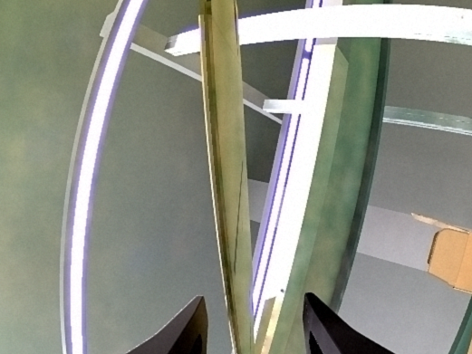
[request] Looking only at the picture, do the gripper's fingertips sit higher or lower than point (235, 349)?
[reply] Higher.
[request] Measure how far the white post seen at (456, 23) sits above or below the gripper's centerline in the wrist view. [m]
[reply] Up by 0.193 m.
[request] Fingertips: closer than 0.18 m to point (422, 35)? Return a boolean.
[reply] False
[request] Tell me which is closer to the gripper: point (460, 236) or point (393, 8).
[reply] Point (460, 236).
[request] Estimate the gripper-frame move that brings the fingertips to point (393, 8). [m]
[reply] Right by 0.209 m, up by 0.212 m and forward by 0.327 m.
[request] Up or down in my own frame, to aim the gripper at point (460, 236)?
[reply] Down.
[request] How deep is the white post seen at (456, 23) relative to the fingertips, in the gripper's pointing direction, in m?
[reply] Approximately 0.262 m.
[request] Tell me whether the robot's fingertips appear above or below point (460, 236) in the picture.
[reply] Below.
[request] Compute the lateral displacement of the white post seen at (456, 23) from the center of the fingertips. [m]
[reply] Right by 0.278 m.
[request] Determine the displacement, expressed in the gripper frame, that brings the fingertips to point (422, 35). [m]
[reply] Right by 0.251 m, up by 0.174 m and forward by 0.312 m.
